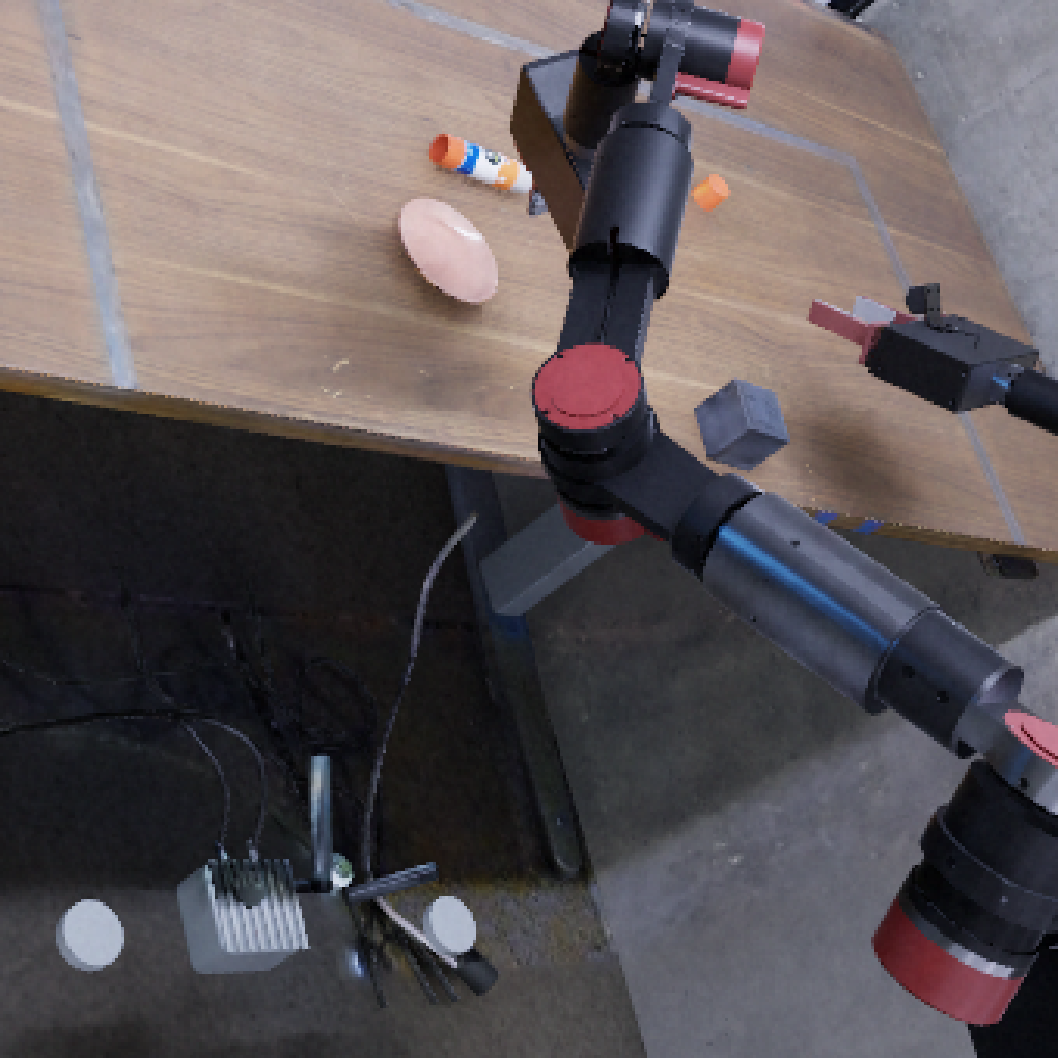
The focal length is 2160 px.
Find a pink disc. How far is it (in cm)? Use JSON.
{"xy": [440, 241], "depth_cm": 172.5}
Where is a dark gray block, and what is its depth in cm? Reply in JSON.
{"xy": [732, 412], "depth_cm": 182.5}
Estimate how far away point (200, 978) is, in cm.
222.7
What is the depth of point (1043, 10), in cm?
256.0
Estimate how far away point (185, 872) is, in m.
2.29
